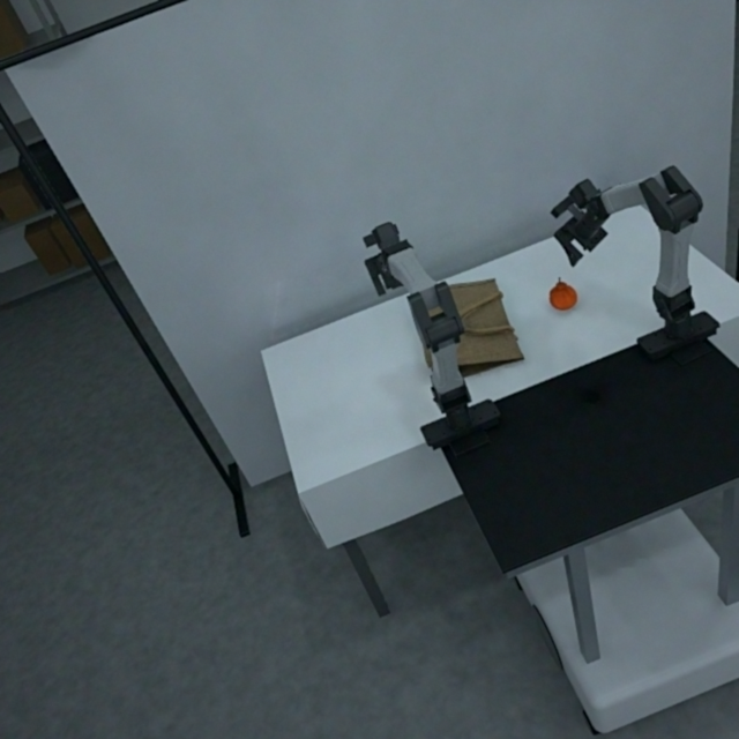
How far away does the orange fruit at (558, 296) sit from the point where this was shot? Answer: I'd estimate 2.25 meters.
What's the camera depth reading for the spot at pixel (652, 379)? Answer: Somewhere near 1.89 meters.
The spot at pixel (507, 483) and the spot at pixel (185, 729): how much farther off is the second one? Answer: 0.65 meters farther.
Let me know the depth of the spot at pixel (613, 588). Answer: Depth: 2.12 meters.
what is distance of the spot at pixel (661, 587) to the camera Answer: Somewhere near 2.09 meters.
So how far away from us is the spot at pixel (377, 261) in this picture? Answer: I'd say 1.95 meters.
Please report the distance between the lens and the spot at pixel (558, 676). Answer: 2.24 meters or so.
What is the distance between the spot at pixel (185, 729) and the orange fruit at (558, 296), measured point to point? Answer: ~1.81 meters
